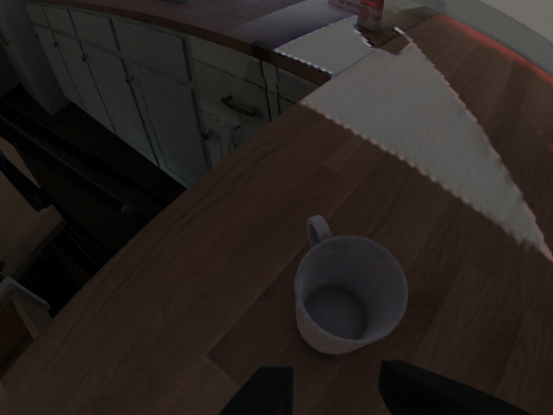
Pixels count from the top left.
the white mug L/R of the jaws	right
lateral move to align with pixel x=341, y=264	3 centimetres to the right
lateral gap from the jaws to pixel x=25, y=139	33 centimetres to the left
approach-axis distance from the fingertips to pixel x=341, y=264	14 centimetres
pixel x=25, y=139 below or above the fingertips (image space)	above
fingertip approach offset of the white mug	16 centimetres
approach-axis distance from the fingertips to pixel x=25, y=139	17 centimetres
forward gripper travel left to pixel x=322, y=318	16 centimetres
